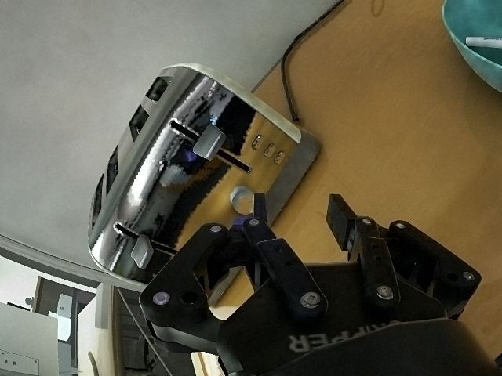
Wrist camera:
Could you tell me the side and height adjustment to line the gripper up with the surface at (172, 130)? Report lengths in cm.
10.5 cm left, 4.0 cm up.
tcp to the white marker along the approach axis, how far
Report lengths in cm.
2.7 cm.
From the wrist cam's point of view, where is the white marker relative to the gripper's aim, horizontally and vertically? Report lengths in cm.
20.7 cm right, 15.7 cm up.
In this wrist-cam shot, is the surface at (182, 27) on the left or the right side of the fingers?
Left.
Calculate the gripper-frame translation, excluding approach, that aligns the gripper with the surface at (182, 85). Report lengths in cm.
9.9 cm left, 8.2 cm up.
